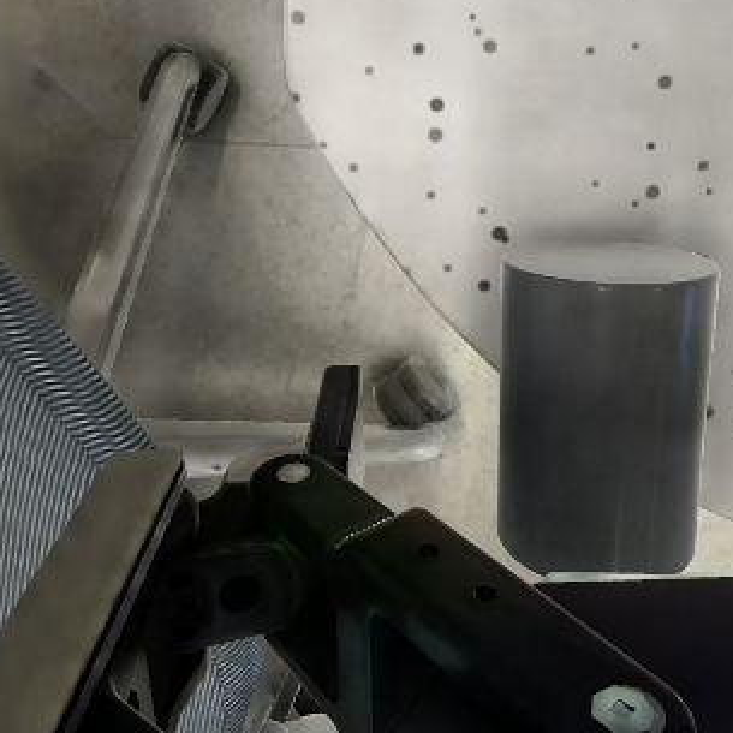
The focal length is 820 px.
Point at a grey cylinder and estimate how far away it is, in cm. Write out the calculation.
Position in the image: (587, 498)
Opposite edges: (500, 407), (706, 410)
Size in the image = √((706 - 500)² + (410 - 407)²) = 206 px
Real size ≈ 4.0 cm
Distance = focal length × real size / size in the image = 820 × 4.0 / 206 = 15.9 cm
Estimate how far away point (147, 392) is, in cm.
79.8
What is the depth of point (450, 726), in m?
0.08
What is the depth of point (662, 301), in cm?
14.7
